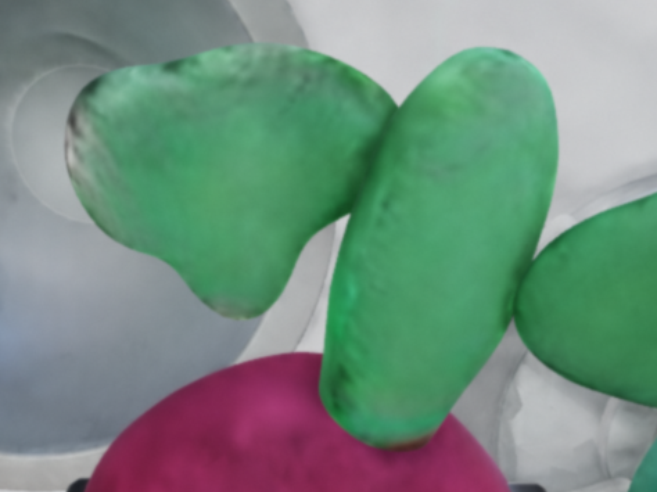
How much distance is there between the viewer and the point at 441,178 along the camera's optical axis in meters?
0.084

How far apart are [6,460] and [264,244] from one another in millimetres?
163

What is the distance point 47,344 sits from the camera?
0.260 meters

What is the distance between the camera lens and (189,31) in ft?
0.782

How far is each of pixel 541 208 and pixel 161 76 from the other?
4.2 cm

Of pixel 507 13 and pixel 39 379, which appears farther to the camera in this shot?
pixel 39 379

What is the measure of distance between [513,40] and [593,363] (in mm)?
114

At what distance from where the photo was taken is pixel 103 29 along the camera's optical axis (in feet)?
0.827

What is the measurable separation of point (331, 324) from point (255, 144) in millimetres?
21

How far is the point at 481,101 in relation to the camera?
8.4 centimetres

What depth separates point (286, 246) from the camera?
95mm

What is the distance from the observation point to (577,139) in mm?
192

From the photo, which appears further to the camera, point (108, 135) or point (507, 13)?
point (507, 13)

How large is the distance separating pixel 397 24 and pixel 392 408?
11.8 cm

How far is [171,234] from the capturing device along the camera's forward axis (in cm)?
9.6

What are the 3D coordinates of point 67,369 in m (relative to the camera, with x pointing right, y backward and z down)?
(-0.077, -0.254, 0.037)

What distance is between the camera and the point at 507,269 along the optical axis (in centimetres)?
8.8

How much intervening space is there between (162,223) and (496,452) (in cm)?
13.1

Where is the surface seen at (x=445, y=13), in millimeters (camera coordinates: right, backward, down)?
(26, -188, -51)

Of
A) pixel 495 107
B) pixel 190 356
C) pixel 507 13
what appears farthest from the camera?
pixel 190 356

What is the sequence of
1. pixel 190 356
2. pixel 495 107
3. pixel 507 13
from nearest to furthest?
pixel 495 107 < pixel 507 13 < pixel 190 356

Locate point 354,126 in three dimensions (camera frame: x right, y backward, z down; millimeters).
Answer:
(3, -91, -13)

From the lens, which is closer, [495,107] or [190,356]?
[495,107]
